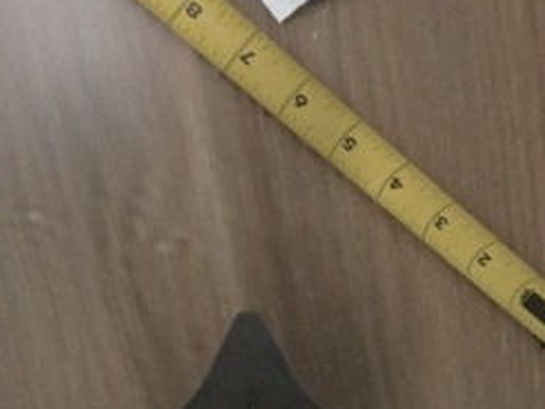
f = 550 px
### Measured from the camera, is the spot at (303,18) farther than the spot at (288,336)?
no

### Measured from the camera, is the spot at (110,294) farther than the spot at (361,374)?
no

### Measured from the camera, is the spot at (25,107) farther than the spot at (450,130)?
no

### What distance is the spot at (107,227) from the camera at, in centimeters?
20.3 cm

### What's the distance between the spot at (288,336) and the spot at (361,374), in centimeters?
3.8 cm

### Now find how far the spot at (303,18) is from the spot at (110,294). Answer in centimeters.
12.8 cm

### Please estimate how far the spot at (25,107) lies from the spot at (107,227). Answer in centimeters.
5.3 cm

